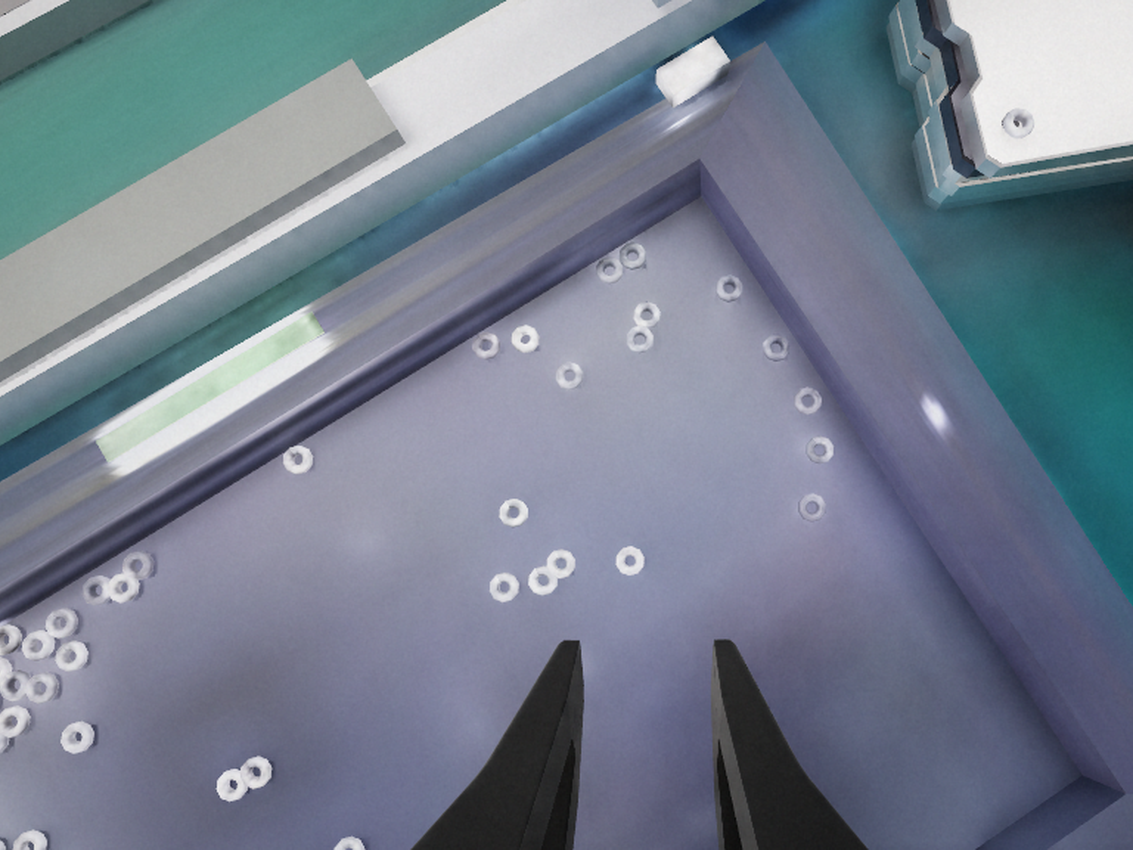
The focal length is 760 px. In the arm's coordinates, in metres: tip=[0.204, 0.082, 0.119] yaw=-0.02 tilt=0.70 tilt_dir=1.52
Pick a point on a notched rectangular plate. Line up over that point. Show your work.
Notched rectangular plate: at (959, 75)
Spot straight below the gripper: (646, 625)
Error right in the image ≈ 0.069 m
Error up in the image ≈ 0.121 m
Image right, in the arm's axes = (cos(yaw), sin(yaw)) = (cos(-0.02), sin(-0.02)) = (1.000, -0.020)
Image up, in the arm's axes = (-sin(yaw), cos(yaw)) = (0.020, 1.000)
Move = error right × image right + error up × image up = 0.069 × (1.000, -0.020) + 0.121 × (0.020, 1.000) = (0.071, 0.120) m
New position = tip + move = (0.204, 0.082) + (0.071, 0.120) = (0.275, 0.202) m
Length of the move = √(0.071² + 0.120²) = 0.139 m
Lined up before the move (within 0.02 m)? 0.139 ≥ 0.02, so no
